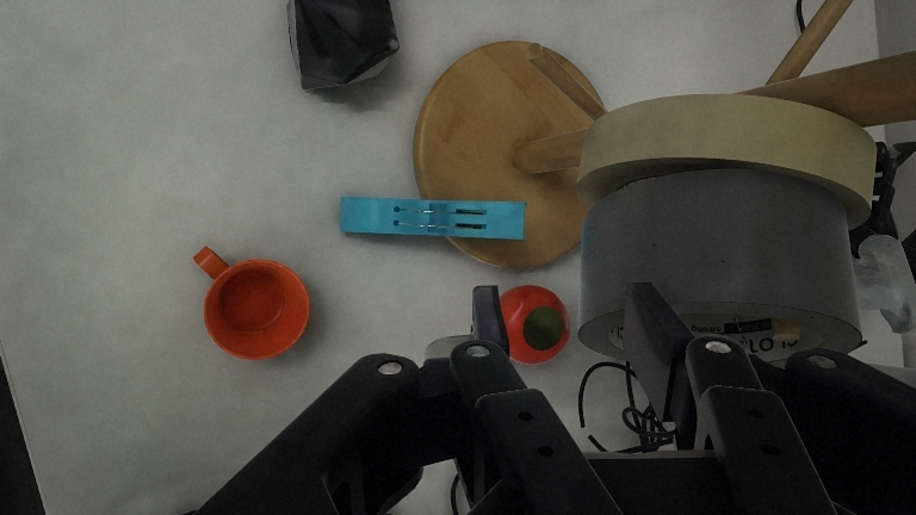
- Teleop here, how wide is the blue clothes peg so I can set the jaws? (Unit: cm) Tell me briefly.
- 2.2 centimeters, roughly.
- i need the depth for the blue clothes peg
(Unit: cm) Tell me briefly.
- Somewhere near 38.3 centimeters.
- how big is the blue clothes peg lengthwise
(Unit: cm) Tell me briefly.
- My estimate is 12.0 centimeters.
